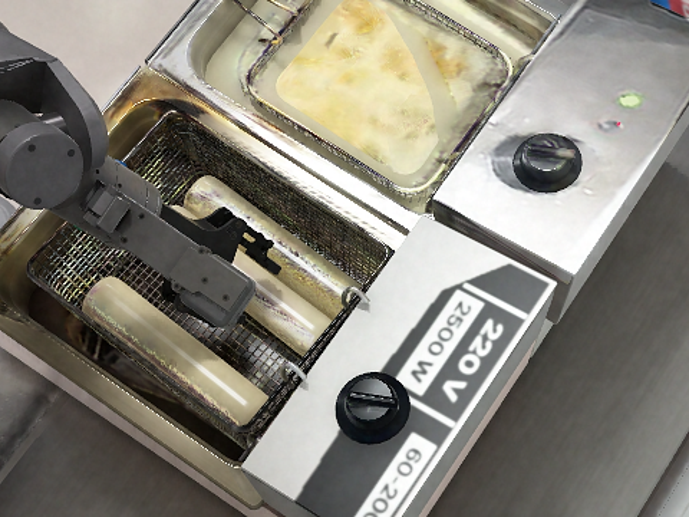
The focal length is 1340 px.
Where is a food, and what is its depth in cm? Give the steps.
Position in the image: (329, 84)
Endpoints: (310, 40), (434, 121)
Size in the image = sqrt((434 - 310)^2 + (121 - 40)^2) = 148 px
Physical size: about 14.4 cm
Distance = focal length * physical size / size in the image = 1340 * 14.4 / 148 = 130.4 cm
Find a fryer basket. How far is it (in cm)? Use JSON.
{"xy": [272, 402], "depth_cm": 105.3}
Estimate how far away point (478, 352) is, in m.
1.001
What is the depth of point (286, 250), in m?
1.176
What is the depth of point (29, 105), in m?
0.979
